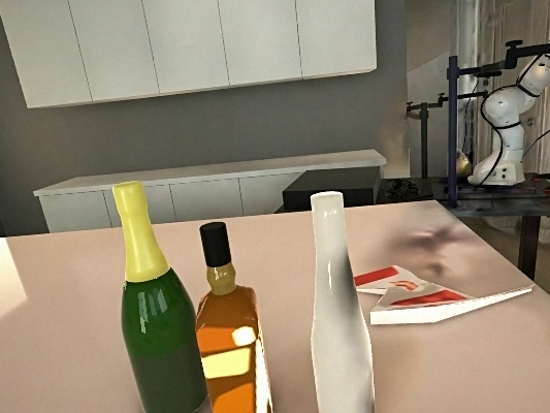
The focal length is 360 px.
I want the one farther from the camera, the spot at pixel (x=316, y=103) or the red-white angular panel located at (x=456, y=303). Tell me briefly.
The farther one is the spot at pixel (x=316, y=103).
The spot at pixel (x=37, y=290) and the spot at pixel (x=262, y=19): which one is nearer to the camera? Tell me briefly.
The spot at pixel (x=37, y=290), it seems.
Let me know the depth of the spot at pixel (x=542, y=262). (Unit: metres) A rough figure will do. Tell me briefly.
The spot at pixel (x=542, y=262) sits about 2.5 m away.
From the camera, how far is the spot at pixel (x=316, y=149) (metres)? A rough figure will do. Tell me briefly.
It's roughly 2.7 m from the lens.
